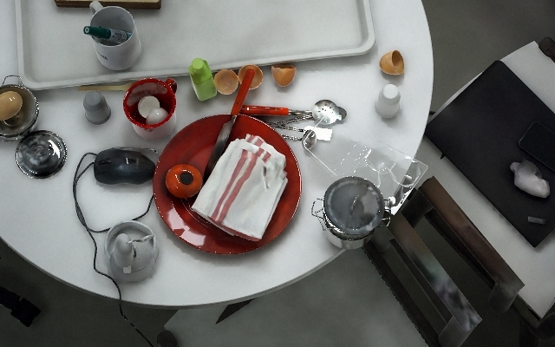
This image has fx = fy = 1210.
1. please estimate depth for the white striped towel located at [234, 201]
It's 2.03 metres away.
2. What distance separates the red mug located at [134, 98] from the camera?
The depth is 2.13 metres.
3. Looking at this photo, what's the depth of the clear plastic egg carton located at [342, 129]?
Somewhere near 2.13 metres.
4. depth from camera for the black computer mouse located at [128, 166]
Its depth is about 2.09 metres.
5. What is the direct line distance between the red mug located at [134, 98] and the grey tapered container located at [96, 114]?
It comes to 0.07 metres.
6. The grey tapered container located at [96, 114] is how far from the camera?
The camera is 2.12 metres from the grey tapered container located at [96, 114].
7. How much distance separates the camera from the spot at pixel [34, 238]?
2.09 metres.
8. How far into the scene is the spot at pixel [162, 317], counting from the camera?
I'd estimate 2.79 metres.
